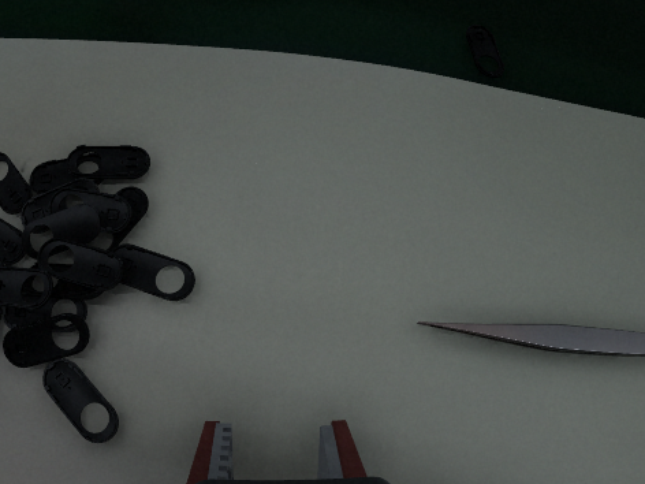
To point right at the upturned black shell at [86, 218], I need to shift 65 mm left and 52 mm up.
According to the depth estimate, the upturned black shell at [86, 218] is 175 mm from the camera.
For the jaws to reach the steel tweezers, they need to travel 92 mm right, 16 mm up and 32 mm forward.
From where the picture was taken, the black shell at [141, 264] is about 175 mm away.
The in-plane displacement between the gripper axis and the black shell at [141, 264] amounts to 45 mm left and 36 mm up.
